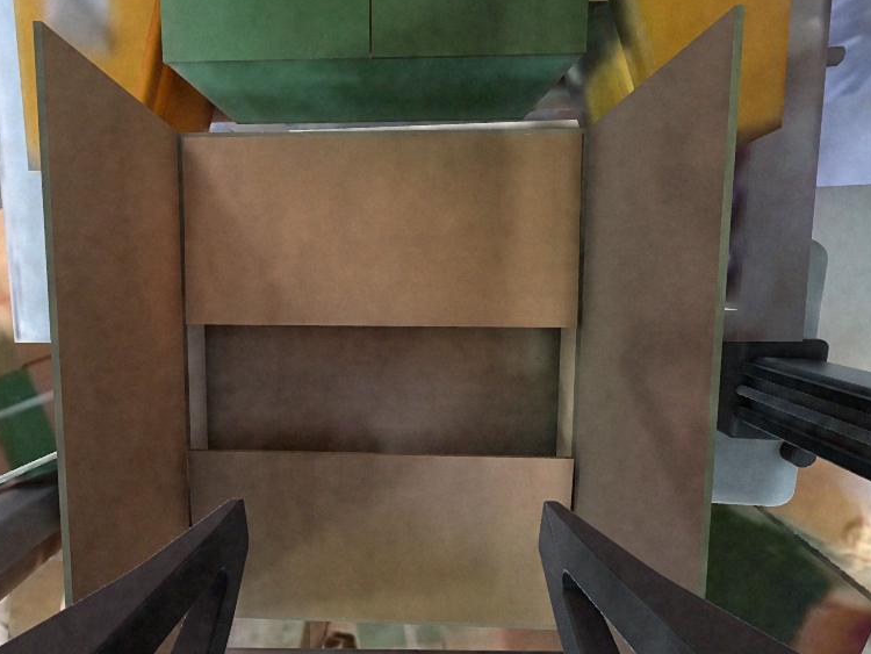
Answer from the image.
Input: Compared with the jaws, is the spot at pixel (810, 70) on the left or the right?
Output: Right.
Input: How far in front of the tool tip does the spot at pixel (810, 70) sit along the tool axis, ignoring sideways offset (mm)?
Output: 232mm forward.
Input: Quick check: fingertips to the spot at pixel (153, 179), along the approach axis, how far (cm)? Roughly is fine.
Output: Estimated 11cm.
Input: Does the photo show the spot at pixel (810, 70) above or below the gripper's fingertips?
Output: The spot at pixel (810, 70) appears above the gripper's fingertips in the photo.
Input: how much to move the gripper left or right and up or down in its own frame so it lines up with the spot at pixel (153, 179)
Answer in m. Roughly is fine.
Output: Go 0.10m left and 0.07m up.
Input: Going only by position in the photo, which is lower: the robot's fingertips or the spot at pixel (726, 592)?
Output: The spot at pixel (726, 592) is lower in the photo.
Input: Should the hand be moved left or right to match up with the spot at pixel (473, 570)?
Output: Right, as far as I can tell.
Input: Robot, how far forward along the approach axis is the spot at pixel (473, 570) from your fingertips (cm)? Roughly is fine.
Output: The spot at pixel (473, 570) is 8cm ahead.
